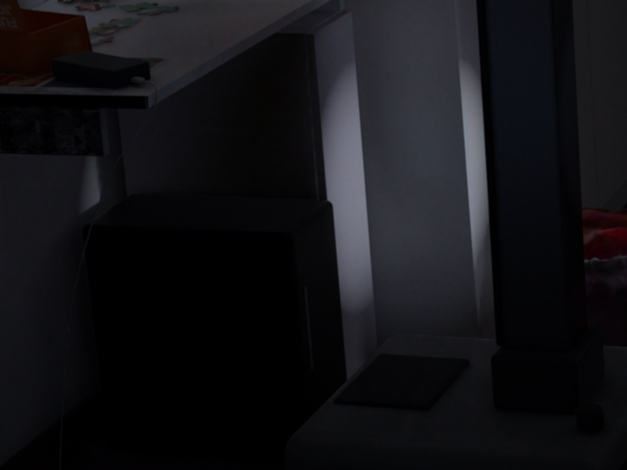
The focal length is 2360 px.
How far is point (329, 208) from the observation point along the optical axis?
3817 millimetres

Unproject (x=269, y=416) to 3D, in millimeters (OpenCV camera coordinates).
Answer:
(-70, 292, 3781)

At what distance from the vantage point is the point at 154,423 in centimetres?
386.7

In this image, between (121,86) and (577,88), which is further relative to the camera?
(577,88)

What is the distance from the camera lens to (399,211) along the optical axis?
400.7 centimetres

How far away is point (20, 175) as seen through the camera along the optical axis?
3.71 metres

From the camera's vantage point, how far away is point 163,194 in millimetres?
3967

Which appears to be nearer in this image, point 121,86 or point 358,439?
point 121,86

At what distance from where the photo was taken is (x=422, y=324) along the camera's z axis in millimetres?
4057

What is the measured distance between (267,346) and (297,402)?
102 millimetres

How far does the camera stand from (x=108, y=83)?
123.34 inches

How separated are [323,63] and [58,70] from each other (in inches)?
27.91

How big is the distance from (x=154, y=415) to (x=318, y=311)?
328 millimetres

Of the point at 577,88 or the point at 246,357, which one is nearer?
the point at 246,357

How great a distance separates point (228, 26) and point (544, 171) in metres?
0.52

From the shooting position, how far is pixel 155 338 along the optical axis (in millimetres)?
3816

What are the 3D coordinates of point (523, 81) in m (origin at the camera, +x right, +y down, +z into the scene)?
(0.293, -0.215, 3.285)

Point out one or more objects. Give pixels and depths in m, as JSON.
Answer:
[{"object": "printed picture sheet", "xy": [47, 81], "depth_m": 3.208}, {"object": "cable", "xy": [137, 80], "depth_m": 3.131}, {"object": "black case", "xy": [174, 341], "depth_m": 3.804}, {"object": "dark rectangular block", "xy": [94, 68], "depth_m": 3.150}]
